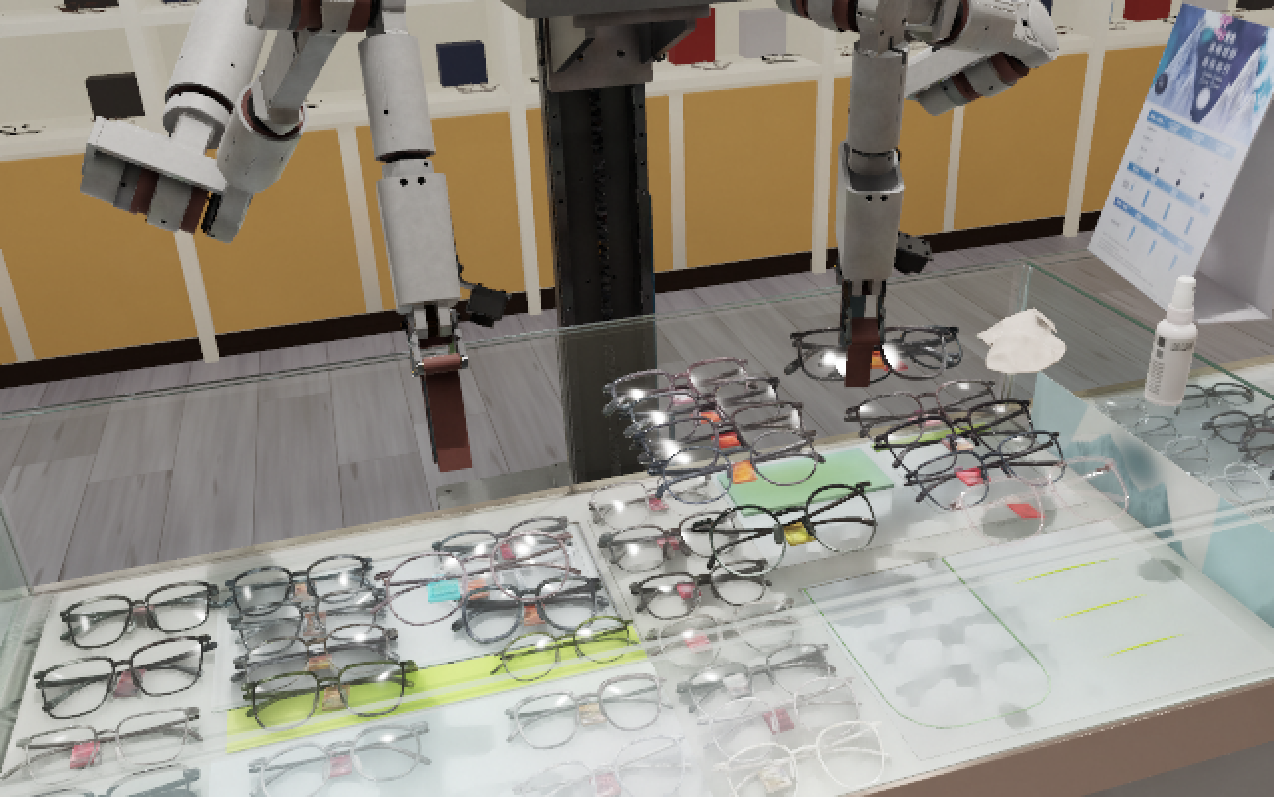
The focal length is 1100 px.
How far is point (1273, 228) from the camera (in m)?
1.103
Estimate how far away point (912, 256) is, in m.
0.903
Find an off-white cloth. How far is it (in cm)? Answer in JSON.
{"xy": [1008, 345], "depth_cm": 106.6}
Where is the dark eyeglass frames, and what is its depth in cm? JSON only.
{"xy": [793, 453], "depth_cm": 89.5}
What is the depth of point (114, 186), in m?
0.940
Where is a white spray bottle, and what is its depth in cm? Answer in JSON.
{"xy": [1173, 355], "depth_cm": 95.7}
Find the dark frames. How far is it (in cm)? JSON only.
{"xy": [904, 355], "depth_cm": 98.1}
